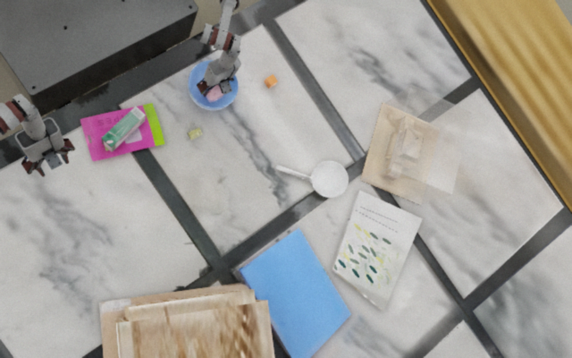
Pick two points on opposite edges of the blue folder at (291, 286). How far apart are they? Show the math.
Real size ≈ 32.0 cm
Edges: (268, 249), (325, 341)
Size in pixels = √((325 - 268)² + (341 - 249)²) = 108 px
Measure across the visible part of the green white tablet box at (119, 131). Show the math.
Real size ≈ 13.7 cm
Edges: (105, 146), (141, 111)
Size in pixels = √((141 - 105)² + (146 - 111)²) = 50 px
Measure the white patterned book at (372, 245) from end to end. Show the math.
Real size ≈ 29.3 cm
Edges: (354, 288), (390, 204)
Size in pixels = √((390 - 354)² + (288 - 204)²) = 91 px
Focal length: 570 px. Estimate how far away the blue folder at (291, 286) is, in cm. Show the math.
Depth = focal length · real size / size in pixels = 570 · 32.0 / 108 = 168.9 cm
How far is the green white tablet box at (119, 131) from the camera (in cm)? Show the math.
Depth = focal length · real size / size in pixels = 570 · 13.7 / 50 = 156.2 cm
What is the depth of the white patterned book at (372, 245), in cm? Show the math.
Depth = focal length · real size / size in pixels = 570 · 29.3 / 91 = 183.5 cm
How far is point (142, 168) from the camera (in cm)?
161.4
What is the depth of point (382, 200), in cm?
182.4
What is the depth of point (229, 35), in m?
1.362
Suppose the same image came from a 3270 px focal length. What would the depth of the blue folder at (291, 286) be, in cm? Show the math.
Depth = focal length · real size / size in pixels = 3270 · 32.0 / 108 = 968.9 cm
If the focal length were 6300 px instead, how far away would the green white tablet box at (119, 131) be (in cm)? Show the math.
Depth = focal length · real size / size in pixels = 6300 · 13.7 / 50 = 1726.2 cm
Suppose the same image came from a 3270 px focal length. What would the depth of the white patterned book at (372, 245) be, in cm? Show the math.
Depth = focal length · real size / size in pixels = 3270 · 29.3 / 91 = 1052.9 cm
